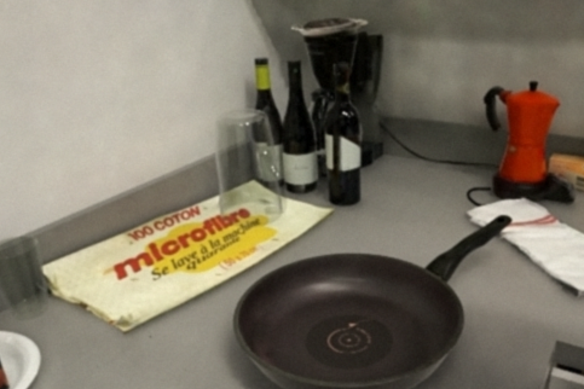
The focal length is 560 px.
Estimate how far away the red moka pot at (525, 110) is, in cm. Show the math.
Physical size ≈ 19.2 cm
Edges: (520, 91), (532, 182)
Apparent size = √((532 - 520)² + (182 - 91)²) = 92 px
Distance = focal length · physical size / apparent size = 560 · 19.2 / 92 = 116.9 cm
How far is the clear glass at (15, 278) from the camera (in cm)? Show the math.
Physical size ≈ 12.9 cm
Edges: (8, 237), (24, 320)
Apparent size = √((24 - 8)² + (320 - 237)²) = 85 px
Distance = focal length · physical size / apparent size = 560 · 12.9 / 85 = 85.0 cm
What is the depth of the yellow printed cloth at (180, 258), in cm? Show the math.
Physical size ≈ 51.2 cm
Edges: (73, 303), (311, 204)
Apparent size = √((311 - 73)² + (303 - 204)²) = 258 px
Distance = focal length · physical size / apparent size = 560 · 51.2 / 258 = 111.1 cm
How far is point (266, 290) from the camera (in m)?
0.844
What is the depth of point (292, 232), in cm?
109.9
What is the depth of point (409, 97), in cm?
145.7
